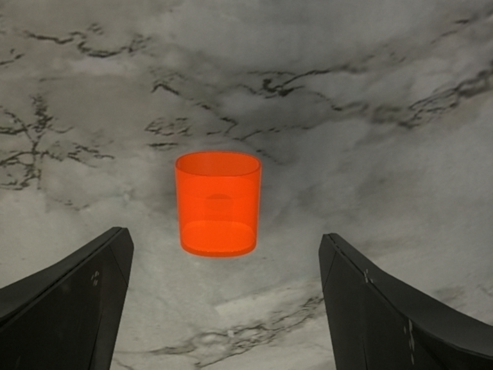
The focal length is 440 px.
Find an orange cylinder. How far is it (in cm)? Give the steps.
Pixel: (225, 205)
Edges: (218, 151), (218, 257)
Size in pixels = 257 - 151 = 106 px
Physical size ~ 3.5 cm
Distance from the camera = focal length * physical size / size in pixels = 440 * 3.5 / 106 = 14.5 cm
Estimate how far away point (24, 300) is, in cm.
8.0
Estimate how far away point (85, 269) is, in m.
0.10
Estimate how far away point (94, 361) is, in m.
0.11
